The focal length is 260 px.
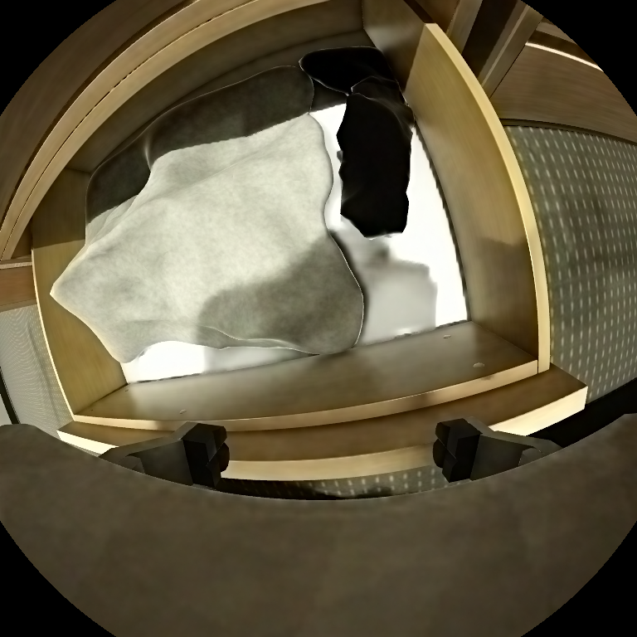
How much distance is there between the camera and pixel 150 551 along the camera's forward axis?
0.02m

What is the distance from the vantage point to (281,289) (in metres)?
0.25

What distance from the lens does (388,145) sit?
0.656 ft

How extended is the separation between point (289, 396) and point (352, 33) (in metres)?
0.48

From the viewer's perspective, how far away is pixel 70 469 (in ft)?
0.09

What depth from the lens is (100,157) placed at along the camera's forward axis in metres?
0.31

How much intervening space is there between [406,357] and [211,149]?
32.6 cm

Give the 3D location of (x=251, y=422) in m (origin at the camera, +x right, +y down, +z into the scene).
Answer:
(-0.051, 0.079, 0.182)

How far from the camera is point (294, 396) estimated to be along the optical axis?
206mm

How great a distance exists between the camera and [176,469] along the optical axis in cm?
6.4

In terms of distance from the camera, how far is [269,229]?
24.8cm

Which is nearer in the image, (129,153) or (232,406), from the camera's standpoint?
(232,406)

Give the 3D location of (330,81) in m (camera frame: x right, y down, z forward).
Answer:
(0.014, -0.284, 0.220)

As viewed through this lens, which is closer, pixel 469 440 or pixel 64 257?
pixel 469 440

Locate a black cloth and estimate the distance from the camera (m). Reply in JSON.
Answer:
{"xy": [366, 181], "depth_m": 0.215}

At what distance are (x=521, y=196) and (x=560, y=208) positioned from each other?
0.30 metres

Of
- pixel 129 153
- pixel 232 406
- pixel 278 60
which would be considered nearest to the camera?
pixel 232 406

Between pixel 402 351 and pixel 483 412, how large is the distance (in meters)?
0.12

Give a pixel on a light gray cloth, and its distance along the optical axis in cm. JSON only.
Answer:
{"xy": [228, 271], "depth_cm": 26.0}
